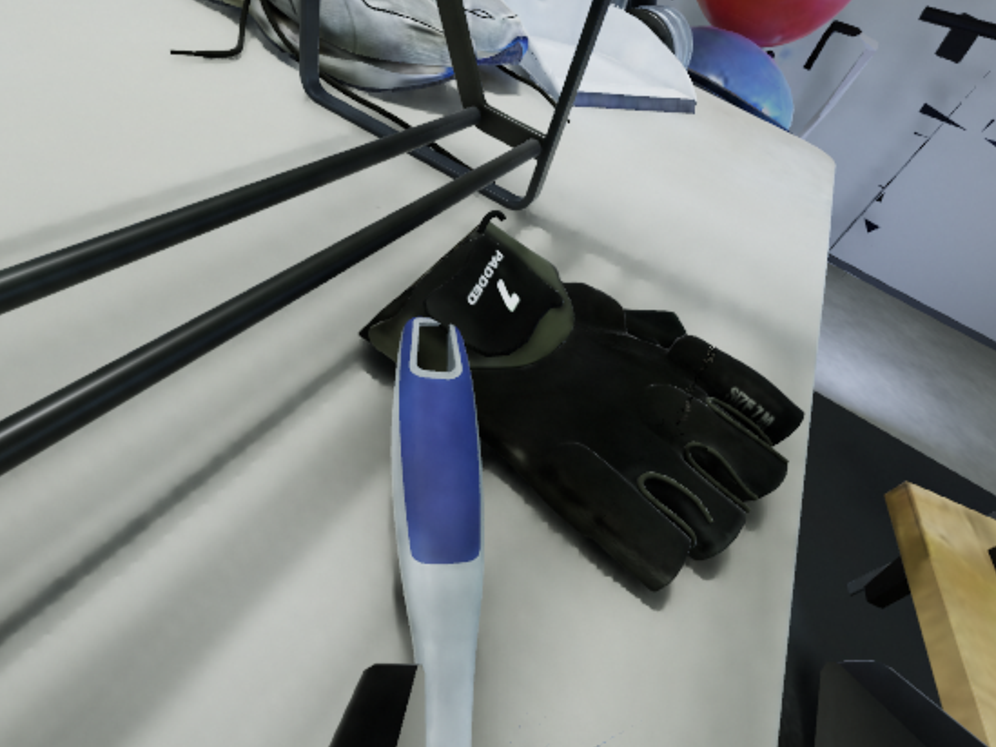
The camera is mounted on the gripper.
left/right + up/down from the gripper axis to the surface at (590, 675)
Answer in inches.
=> The in-plane displacement from the gripper axis to the surface at (590, 675) amounts to 0.5 inches right and 1.8 inches down.
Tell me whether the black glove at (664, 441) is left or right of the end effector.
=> right
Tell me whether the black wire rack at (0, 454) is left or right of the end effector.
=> left
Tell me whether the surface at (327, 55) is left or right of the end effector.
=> left
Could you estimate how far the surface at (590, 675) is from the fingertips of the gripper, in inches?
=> I estimate 3.5 inches.
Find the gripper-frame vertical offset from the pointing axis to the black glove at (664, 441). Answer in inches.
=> You'd move 0.6 inches up.
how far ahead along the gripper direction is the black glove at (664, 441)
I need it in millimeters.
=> 124 millimeters or so.
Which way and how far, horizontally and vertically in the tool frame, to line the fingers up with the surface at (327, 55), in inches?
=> The gripper should go 5.4 inches left and 10.2 inches up.
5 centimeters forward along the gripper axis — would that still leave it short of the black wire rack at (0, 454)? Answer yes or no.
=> no
